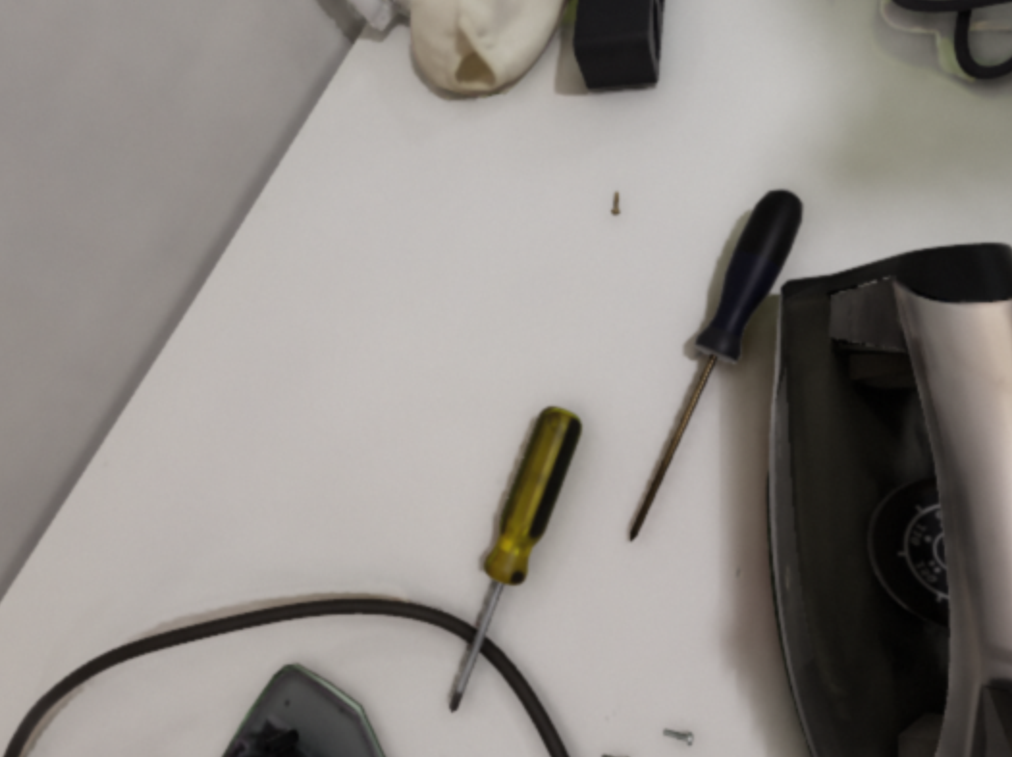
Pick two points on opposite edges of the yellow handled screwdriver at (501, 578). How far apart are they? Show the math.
Actual span ≈ 15.4 cm
Endpoints: (451, 712), (565, 408)
Span in pixels = sqrt((565 - 451)^2 + (712 - 408)^2) = 325 px
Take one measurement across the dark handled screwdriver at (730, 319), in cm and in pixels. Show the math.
Actual span ≈ 18.8 cm
Endpoints: (630, 539), (789, 190)
Span in pixels = sqrt((789 - 630)^2 + (539 - 190)^2) = 384 px
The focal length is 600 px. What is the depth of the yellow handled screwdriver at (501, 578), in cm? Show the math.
Depth = focal length * actual span / span in pixels = 600 * 15.4 / 325 = 28.4 cm
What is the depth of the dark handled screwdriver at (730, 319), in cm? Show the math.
Depth = focal length * actual span / span in pixels = 600 * 18.8 / 384 = 29.4 cm
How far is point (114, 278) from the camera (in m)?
0.380
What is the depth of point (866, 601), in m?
0.220
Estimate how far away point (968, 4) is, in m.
0.305
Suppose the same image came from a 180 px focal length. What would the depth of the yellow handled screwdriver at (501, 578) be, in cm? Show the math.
Depth = focal length * actual span / span in pixels = 180 * 15.4 / 325 = 8.5 cm
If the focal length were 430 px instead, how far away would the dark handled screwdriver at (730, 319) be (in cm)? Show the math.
Depth = focal length * actual span / span in pixels = 430 * 18.8 / 384 = 21.1 cm
